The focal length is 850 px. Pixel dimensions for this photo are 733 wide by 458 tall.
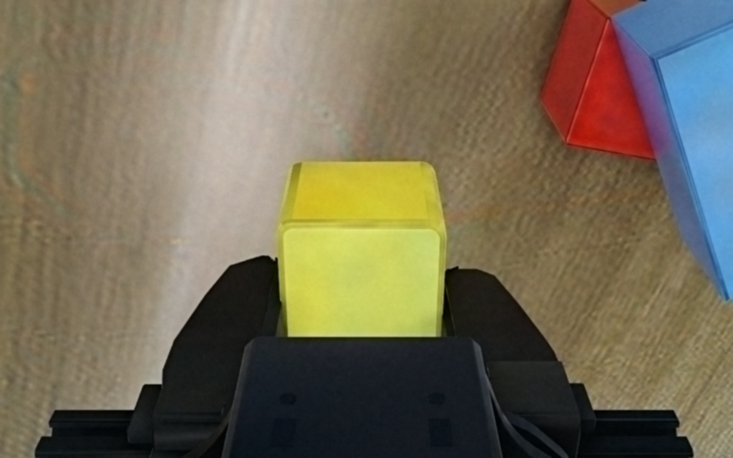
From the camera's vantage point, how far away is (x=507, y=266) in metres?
0.250

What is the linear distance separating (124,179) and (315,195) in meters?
0.100

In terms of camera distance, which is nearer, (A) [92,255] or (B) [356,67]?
(B) [356,67]

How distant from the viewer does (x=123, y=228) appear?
0.794 ft

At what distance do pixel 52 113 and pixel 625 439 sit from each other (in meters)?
0.167

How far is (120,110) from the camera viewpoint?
225 millimetres

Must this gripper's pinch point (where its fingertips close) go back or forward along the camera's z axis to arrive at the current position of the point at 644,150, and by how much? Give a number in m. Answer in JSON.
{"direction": "forward", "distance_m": 0.025}

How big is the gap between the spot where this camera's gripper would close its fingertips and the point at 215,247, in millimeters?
84

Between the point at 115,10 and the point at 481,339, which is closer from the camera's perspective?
the point at 481,339

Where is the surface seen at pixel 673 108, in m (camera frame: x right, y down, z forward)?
(0.059, -0.023, 0.162)

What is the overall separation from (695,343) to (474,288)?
134mm

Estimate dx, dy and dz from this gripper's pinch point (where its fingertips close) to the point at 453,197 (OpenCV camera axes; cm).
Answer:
(2.5, -2.6, 6.5)

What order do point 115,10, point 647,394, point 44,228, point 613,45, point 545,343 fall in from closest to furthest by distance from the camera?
1. point 545,343
2. point 613,45
3. point 115,10
4. point 44,228
5. point 647,394

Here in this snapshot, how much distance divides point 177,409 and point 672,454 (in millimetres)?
75

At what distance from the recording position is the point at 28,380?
267 mm

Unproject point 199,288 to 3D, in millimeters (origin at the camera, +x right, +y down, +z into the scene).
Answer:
(-50, 18, 252)

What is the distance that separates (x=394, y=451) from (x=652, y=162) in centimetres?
17.3

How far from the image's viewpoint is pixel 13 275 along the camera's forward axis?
249mm

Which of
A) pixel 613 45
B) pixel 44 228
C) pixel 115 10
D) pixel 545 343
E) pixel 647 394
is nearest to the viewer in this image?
pixel 545 343

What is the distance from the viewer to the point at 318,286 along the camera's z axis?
0.492ft

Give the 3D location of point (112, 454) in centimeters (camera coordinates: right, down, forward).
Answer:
(-3.9, 3.4, 13.0)

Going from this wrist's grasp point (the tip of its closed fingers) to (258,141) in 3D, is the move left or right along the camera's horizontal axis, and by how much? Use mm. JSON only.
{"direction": "left", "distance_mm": 28}

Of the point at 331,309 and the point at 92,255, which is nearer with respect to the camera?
the point at 331,309

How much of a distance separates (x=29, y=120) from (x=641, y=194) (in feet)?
0.554

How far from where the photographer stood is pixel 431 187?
0.157m

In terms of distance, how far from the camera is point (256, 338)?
0.335ft

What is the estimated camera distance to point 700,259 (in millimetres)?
193
